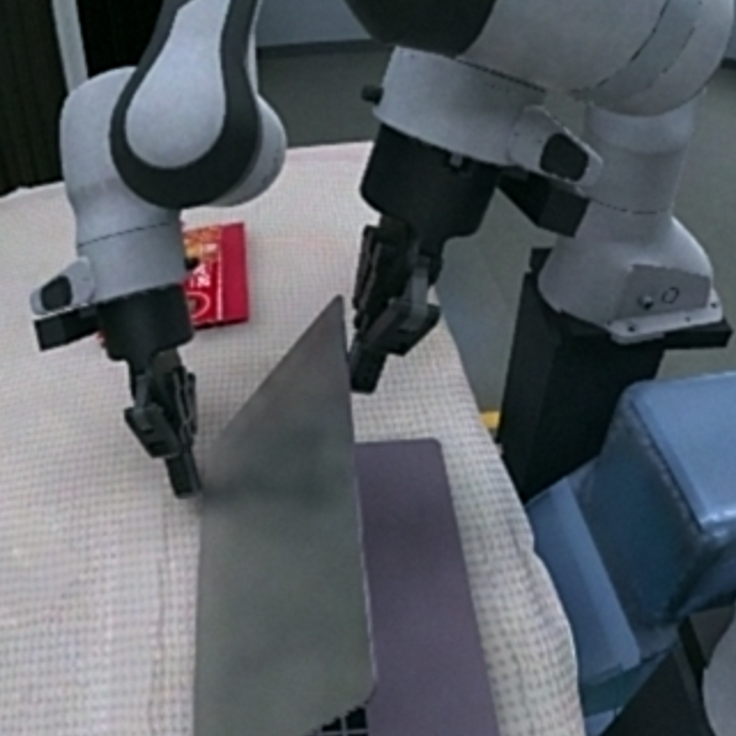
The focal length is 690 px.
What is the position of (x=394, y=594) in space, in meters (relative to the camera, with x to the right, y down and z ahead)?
(0.019, 0.171, 0.506)

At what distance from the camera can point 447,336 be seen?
745mm

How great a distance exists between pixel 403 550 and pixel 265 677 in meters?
0.194

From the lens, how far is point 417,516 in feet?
1.840

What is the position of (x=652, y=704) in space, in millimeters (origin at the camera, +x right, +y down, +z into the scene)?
(238, 285, 504)

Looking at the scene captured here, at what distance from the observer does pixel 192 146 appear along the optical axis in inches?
15.53

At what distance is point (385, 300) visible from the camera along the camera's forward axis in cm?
41.0

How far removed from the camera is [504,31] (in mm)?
225

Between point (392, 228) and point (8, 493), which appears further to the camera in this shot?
point (8, 493)

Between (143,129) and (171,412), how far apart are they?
0.235m

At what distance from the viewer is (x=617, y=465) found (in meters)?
0.672

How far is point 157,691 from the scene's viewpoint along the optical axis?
0.459 metres

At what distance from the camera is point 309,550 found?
38.2 cm

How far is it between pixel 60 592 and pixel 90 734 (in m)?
0.129

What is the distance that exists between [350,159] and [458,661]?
81.5 cm
